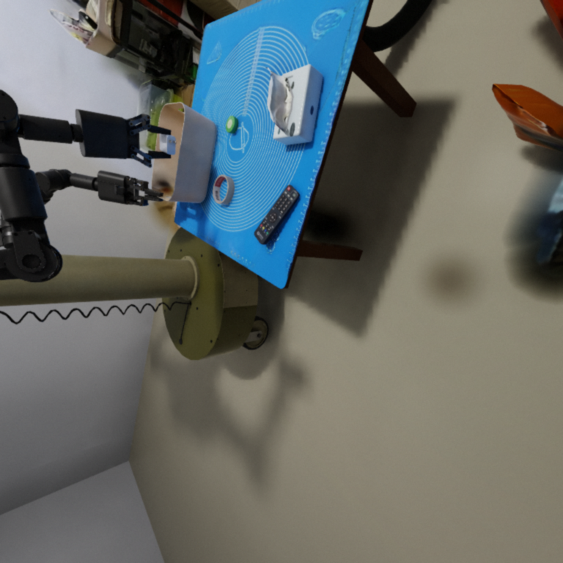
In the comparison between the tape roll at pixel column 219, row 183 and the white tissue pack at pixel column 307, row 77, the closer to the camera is the white tissue pack.
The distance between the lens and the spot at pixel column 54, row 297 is 848 mm.
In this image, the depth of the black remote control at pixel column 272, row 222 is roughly 683 mm.
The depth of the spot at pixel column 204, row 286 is 1114 mm.
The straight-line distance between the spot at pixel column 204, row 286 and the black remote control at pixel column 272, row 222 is 540 mm.
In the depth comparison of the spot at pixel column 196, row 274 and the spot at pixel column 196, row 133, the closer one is the spot at pixel column 196, row 133.
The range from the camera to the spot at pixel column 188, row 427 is 1988 mm.
